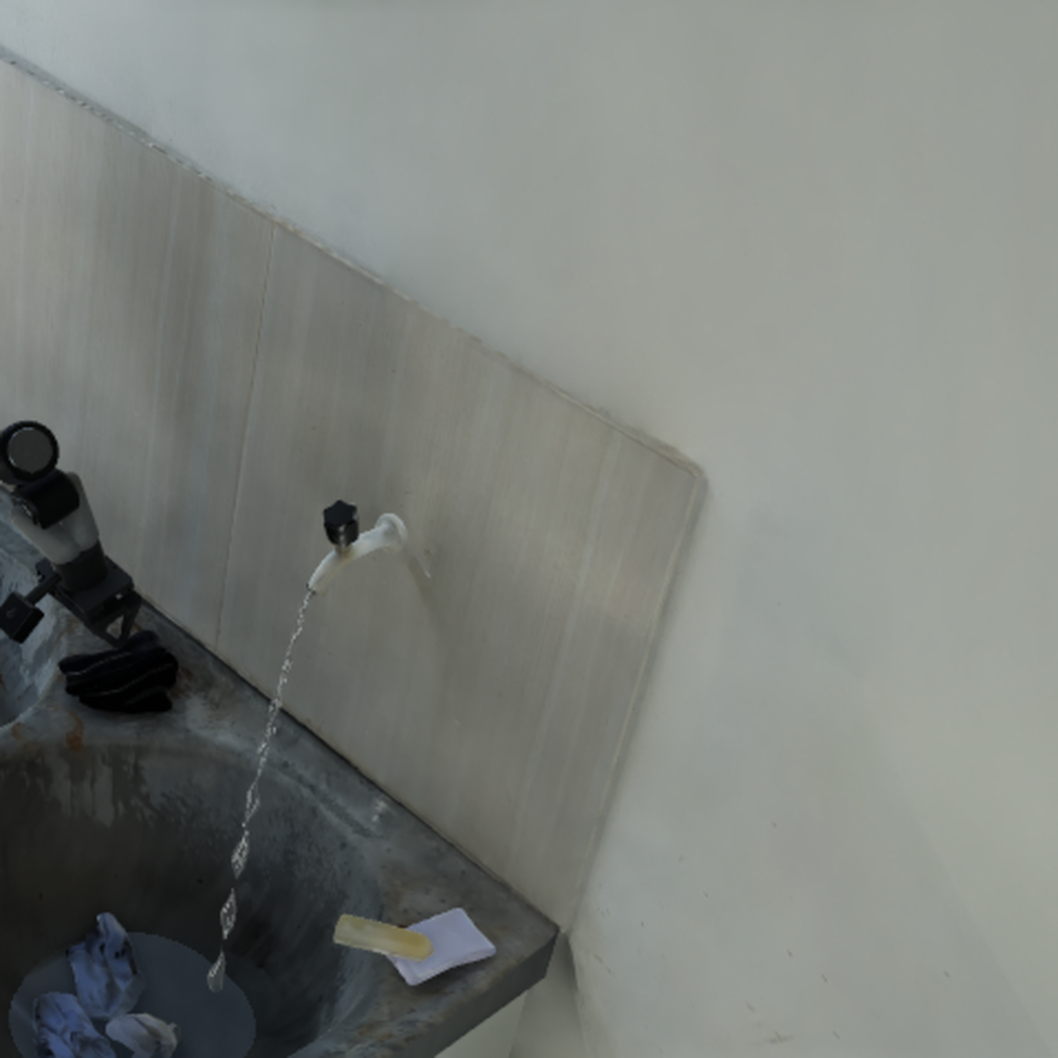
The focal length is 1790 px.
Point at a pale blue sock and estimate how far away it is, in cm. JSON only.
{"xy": [56, 1034], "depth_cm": 184.8}
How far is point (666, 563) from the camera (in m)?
1.57
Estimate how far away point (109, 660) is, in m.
2.06
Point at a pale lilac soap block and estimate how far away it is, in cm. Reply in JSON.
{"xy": [461, 948], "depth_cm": 177.5}
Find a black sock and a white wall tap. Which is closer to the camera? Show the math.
Black sock: at (95, 675), depth: about 203.1 cm
White wall tap: at (384, 530), depth: about 178.4 cm
Compare the depths: 178.4 < 203.1
Closer to the camera: white wall tap
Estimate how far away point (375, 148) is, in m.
1.67
